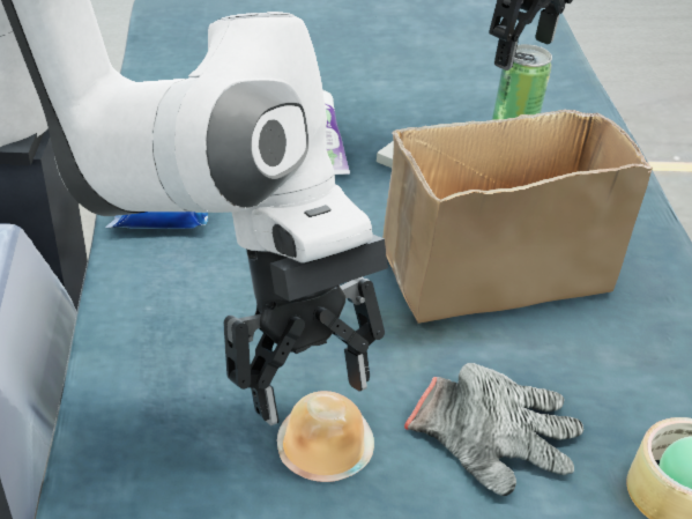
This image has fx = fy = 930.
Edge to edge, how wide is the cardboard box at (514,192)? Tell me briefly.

269 millimeters wide.

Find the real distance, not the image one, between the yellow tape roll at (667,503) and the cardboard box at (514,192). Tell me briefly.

Straight line: 317 millimeters.

